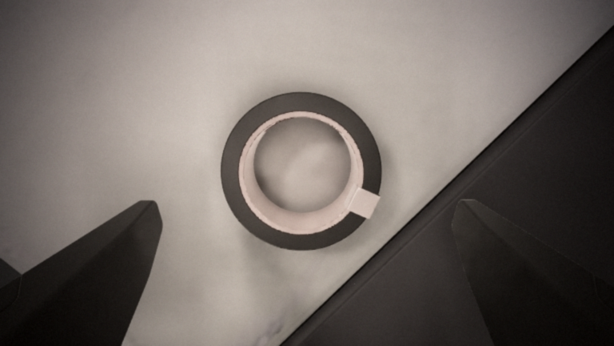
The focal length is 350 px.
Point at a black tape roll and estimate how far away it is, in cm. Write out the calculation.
Position in the image: (268, 111)
Edge pixels: (220, 171), (381, 171)
Size in the image = 381 - 220 = 161 px
Physical size: about 5.4 cm
Distance from the camera = focal length * physical size / size in the image = 350 * 5.4 / 161 = 11.7 cm
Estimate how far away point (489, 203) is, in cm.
12.8
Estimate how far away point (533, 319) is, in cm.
7.0
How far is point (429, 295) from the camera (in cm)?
13.5
